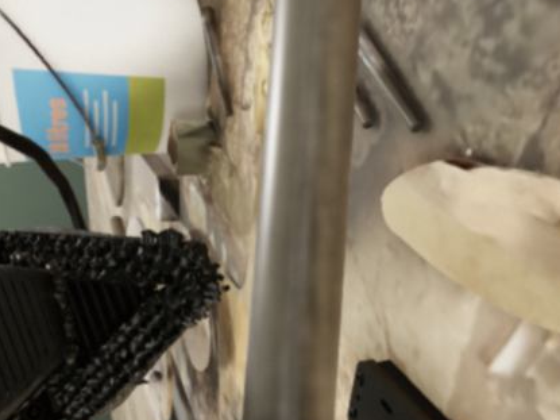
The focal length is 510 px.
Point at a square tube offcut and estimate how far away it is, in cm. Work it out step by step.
Position in the image: (192, 141)
Edges: (194, 120), (194, 175)
Apparent size = 175 − 120 = 55 px
Real size ≈ 7.7 cm
Depth = focal length × real size ÷ apparent size = 510 × 7.7 ÷ 55 = 71.4 cm
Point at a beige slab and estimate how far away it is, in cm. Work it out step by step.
Position in the image: (481, 223)
Edges: (475, 293), (529, 171)
Apparent size = √((529 − 475)² + (293 − 171)²) = 133 px
Real size ≈ 7.4 cm
Depth = focal length × real size ÷ apparent size = 510 × 7.4 ÷ 133 = 28.4 cm
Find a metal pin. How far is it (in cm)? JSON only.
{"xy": [397, 93], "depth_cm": 34.9}
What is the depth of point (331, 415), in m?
0.083
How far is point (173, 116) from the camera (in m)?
0.757
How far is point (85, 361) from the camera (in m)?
0.161
